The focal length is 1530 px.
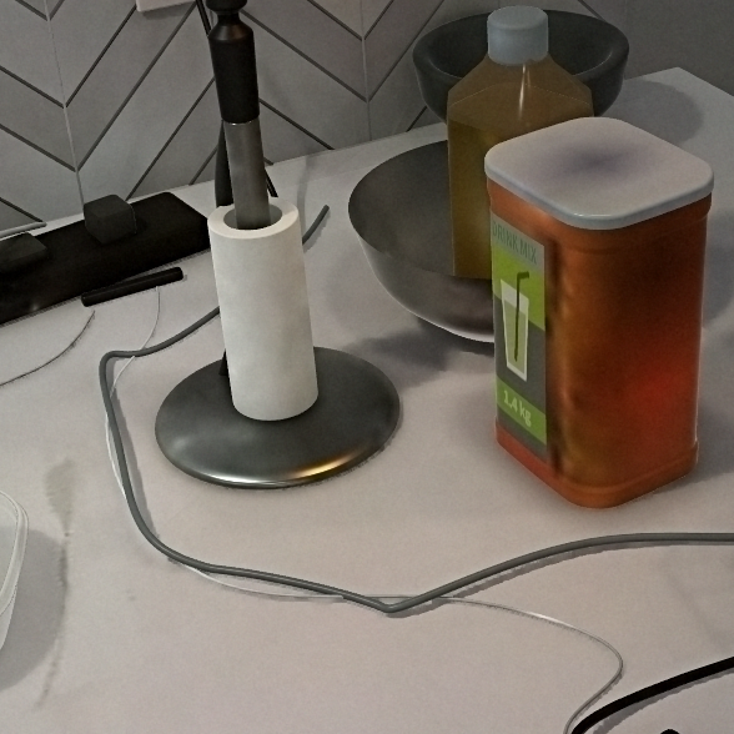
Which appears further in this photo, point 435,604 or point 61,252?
point 61,252

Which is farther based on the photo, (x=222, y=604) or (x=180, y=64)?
(x=180, y=64)

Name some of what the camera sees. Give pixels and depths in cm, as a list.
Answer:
- paper towel holder [265, 417]: 110.4 cm
- orange canister [624, 368]: 96.7 cm
- black power strip [53, 272]: 129.6 cm

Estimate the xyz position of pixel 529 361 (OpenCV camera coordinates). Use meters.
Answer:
(0.108, -0.004, 1.013)

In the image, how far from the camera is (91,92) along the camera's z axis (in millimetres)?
1403

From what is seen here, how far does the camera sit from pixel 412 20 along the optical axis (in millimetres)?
1501

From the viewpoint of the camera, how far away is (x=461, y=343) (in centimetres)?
121.0

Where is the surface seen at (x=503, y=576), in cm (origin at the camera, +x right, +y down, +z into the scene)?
(8.7, 13.3, 97.2)

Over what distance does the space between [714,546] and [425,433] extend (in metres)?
0.231

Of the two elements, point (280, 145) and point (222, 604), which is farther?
point (280, 145)

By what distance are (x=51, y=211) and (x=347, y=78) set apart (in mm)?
317

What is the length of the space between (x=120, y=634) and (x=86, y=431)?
233mm

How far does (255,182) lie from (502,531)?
0.285m

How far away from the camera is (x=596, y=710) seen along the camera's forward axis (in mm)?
854

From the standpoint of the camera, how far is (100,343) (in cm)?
124.9

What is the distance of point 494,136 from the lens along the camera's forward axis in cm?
111.2

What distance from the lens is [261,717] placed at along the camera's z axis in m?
0.883

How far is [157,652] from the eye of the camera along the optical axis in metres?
0.935
